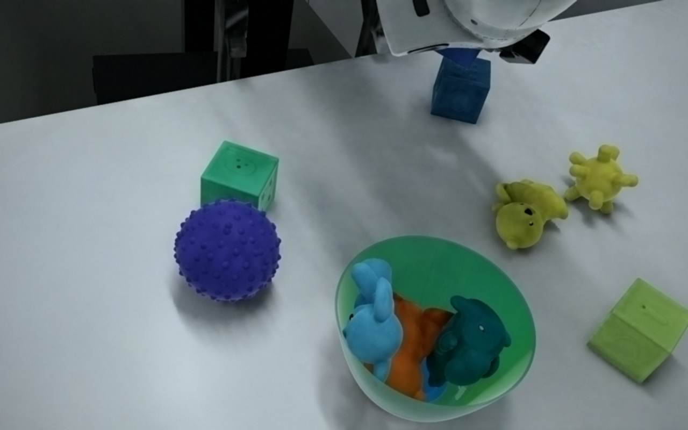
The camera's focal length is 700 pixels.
In terms of distance from the camera, does the dark blue cube at pixel [457, 99] exceed the purple ball at pixel [219, 233]?
A: No B: Yes
B: Yes
How far back from the lens is the surface at [142, 235]?
A: 621 millimeters B: 1093 millimeters
A: 621 millimeters
Find the depth of the lime green cube at pixel [644, 325].
A: 942 millimeters B: 1538 millimeters C: 2512 millimeters D: 577 millimeters
D: 577 millimeters
What's the length of the vector from the yellow animal figurine at pixel [520, 233] to the yellow microbe shaped toy at pixel [600, 171]?
A: 120 millimeters B: 70 millimeters
A: 120 millimeters
At what distance from the camera does the yellow animal figurine at pixel [520, 233] appear?
A: 4131 millimeters B: 659 millimeters C: 1216 millimeters D: 2241 millimeters
B: 659 millimeters
So how far away from us is the yellow microbe shaped toy at pixel [600, 171] in this picture?
A: 1321 millimeters B: 2476 millimeters C: 705 millimeters D: 376 millimeters
C: 705 millimeters
What's the depth to the surface at [176, 203]?
A: 367 millimeters B: 1161 millimeters C: 2066 millimeters D: 652 millimeters
D: 652 millimeters
